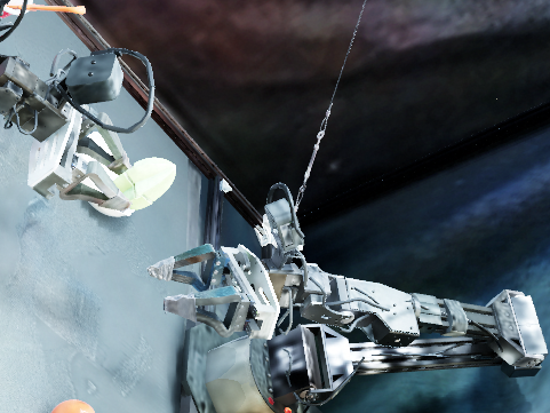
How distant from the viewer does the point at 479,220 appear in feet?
4.701

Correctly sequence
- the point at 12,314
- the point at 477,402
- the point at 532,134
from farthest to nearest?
the point at 532,134 → the point at 477,402 → the point at 12,314

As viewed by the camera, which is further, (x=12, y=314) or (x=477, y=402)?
(x=477, y=402)

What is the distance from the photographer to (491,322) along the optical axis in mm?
1210

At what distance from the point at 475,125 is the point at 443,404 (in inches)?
18.51

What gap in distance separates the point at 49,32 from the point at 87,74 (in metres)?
0.438

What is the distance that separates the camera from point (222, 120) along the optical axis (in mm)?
1528

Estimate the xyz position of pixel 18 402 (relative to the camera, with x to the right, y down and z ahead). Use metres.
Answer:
(-0.267, 0.204, 0.967)

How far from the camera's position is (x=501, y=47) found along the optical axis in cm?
142.9

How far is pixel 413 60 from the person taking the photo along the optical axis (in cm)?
144.5

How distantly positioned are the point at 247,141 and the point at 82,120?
1.851 ft

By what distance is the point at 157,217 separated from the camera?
54.27 inches

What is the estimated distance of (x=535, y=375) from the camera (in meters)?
1.307

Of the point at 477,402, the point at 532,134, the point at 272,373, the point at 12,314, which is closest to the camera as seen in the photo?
the point at 12,314

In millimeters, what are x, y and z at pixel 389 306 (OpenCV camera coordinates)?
(139, 121, 1123)

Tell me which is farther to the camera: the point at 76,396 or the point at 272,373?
the point at 272,373

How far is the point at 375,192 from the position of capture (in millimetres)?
1606

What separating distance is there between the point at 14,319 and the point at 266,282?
0.278 meters

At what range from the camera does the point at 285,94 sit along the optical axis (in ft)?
4.891

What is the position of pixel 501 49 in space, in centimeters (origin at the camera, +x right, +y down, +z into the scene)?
(34.8, -24.0, 143.2)

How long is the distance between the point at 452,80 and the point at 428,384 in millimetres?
478

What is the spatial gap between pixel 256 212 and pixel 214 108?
23.6 centimetres

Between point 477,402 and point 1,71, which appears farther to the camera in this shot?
point 477,402
